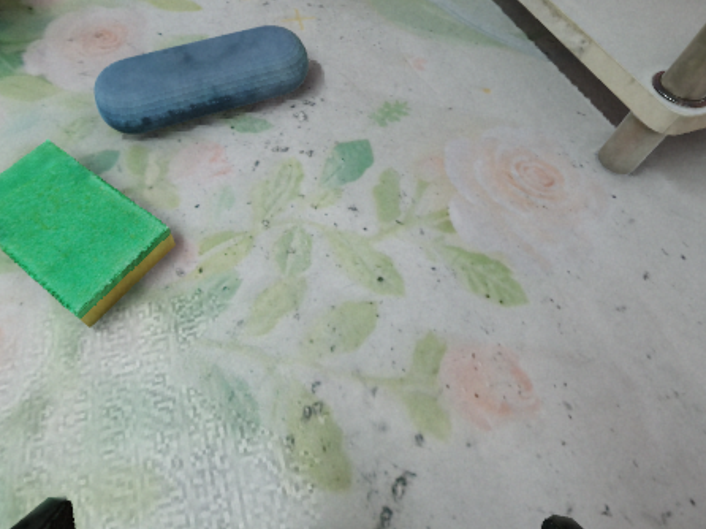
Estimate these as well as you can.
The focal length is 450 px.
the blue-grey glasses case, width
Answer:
5.7 cm wide.
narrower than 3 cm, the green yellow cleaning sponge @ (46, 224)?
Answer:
No.
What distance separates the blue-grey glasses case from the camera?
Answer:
32.1 cm, roughly.
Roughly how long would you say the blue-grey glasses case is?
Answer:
15.4 cm, roughly.
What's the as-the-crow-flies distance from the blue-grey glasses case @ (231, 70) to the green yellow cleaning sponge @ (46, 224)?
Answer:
roughly 15.8 cm
